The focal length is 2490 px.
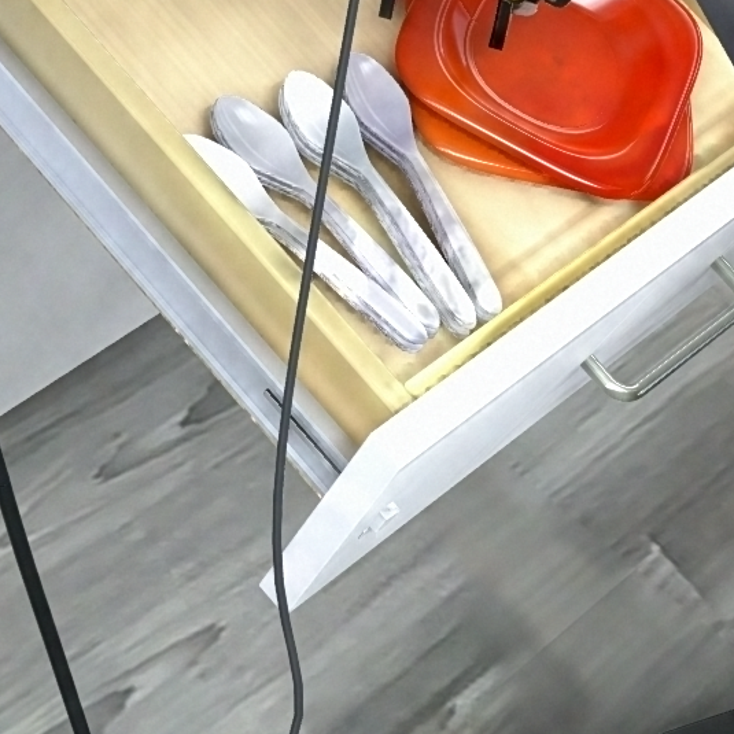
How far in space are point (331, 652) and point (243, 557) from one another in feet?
0.321

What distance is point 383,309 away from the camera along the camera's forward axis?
3.807ft

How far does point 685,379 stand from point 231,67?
0.979 meters

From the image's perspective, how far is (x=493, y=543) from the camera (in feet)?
6.508

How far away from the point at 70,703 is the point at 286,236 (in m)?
0.263

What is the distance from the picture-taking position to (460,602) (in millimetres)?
1948

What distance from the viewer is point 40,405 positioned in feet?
6.261

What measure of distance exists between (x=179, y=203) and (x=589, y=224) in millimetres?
245

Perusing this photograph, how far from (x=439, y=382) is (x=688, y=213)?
15.2cm

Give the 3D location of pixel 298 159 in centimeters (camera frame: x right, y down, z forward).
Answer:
(-3.3, -9.9, 118.5)

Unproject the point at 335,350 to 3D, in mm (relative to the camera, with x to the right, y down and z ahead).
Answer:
(-13, -7, 1068)

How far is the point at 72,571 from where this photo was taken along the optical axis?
185.2 centimetres

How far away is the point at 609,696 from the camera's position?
6.409ft

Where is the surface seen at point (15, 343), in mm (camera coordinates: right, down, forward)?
(-232, -16, 1659)

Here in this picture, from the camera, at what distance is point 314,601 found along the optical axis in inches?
75.08

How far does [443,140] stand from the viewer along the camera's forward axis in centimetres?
122.9

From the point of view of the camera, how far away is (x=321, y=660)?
74.24 inches
